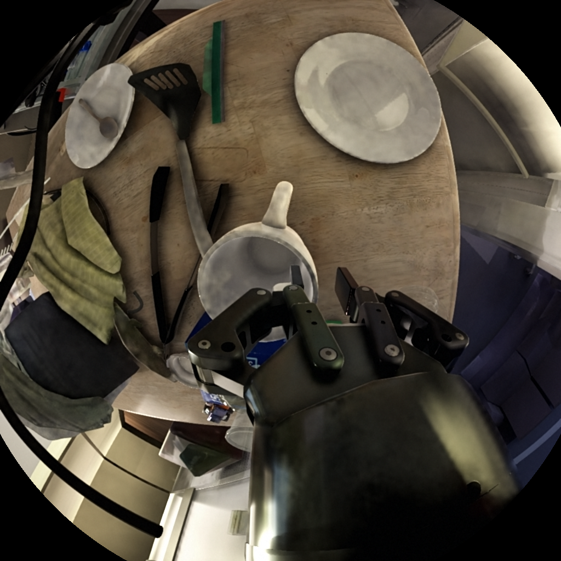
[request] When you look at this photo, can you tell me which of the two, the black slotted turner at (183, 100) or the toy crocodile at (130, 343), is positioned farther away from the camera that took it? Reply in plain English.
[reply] The more distant is the toy crocodile.
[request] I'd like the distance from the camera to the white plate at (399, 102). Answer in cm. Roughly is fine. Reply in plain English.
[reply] It's about 17 centimeters away.
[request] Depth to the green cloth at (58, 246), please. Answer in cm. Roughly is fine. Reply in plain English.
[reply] Maybe 22 centimeters.
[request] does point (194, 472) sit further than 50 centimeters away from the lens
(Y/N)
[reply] Y.
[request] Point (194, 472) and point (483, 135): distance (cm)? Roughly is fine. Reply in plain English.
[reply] Just about 148 centimeters.
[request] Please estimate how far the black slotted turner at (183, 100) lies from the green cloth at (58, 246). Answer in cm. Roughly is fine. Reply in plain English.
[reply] They're about 28 centimeters apart.
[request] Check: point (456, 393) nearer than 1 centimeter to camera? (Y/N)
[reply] N.
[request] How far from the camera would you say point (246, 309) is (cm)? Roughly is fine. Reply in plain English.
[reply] About 10 centimeters from the camera.
